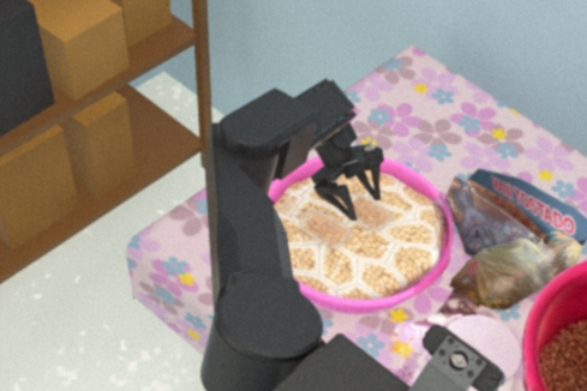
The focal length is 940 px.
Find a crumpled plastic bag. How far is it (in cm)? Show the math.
Position in the image: (497, 271)
Edges: (464, 295), (572, 238)
Size in the image = √((572 - 464)² + (295 - 238)²) = 122 px
Actual size ≈ 22.2 cm
Depth = focal length × actual size / size in the image = 940 × 22.2 / 122 = 171.0 cm
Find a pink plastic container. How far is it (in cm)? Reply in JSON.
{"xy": [401, 175], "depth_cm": 175.1}
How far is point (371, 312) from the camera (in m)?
1.61
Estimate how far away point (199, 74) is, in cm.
269.3
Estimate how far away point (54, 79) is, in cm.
238.5
